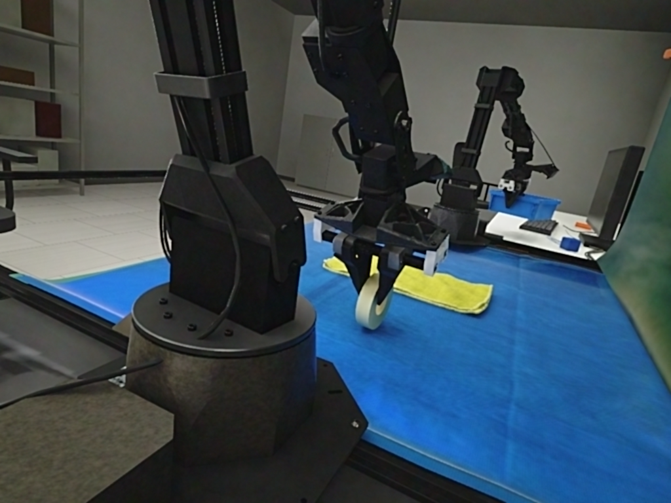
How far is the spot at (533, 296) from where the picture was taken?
31.4 inches
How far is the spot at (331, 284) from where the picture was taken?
26.9 inches
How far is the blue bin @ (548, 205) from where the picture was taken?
56.4 inches
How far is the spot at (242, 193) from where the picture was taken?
9.0 inches
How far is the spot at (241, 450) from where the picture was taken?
10.0 inches
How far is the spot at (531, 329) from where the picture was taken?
25.0 inches
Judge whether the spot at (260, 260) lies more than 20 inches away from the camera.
no
